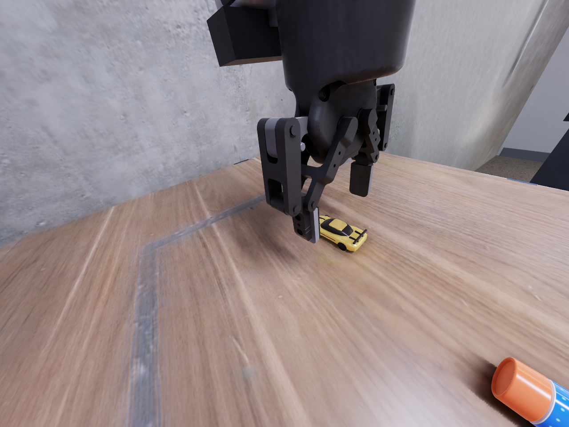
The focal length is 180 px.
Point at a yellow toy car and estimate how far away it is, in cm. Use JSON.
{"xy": [351, 235], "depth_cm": 19.7}
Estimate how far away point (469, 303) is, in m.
0.141
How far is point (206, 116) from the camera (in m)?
0.418
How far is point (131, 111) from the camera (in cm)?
35.1
